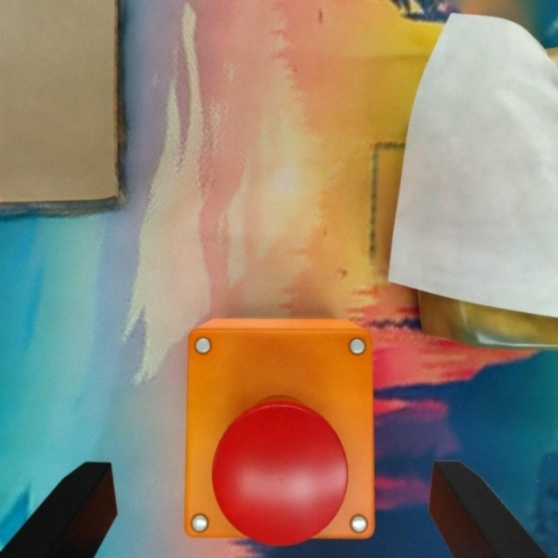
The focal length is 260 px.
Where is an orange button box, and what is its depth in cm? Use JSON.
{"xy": [302, 481], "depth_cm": 7.3}
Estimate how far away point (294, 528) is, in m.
0.073
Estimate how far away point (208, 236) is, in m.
0.164
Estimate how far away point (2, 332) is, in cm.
16.1
